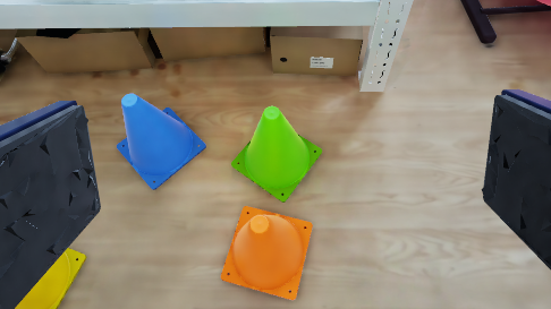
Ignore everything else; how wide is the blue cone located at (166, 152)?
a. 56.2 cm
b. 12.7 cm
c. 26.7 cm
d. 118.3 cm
b. 12.7 cm
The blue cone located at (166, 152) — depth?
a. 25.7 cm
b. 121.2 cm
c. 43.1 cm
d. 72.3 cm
d. 72.3 cm
